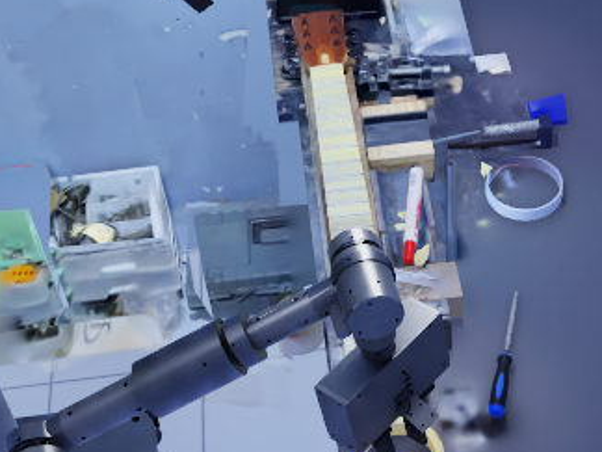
How far away from the viewer does the spot at 337,153 sit in feet?

5.4

What's the depth of the whitish plastic crate @ 136,248 in this frame in feet?

8.2

From this vantage point, how far off is the spot at 424,71 in feet?

6.0

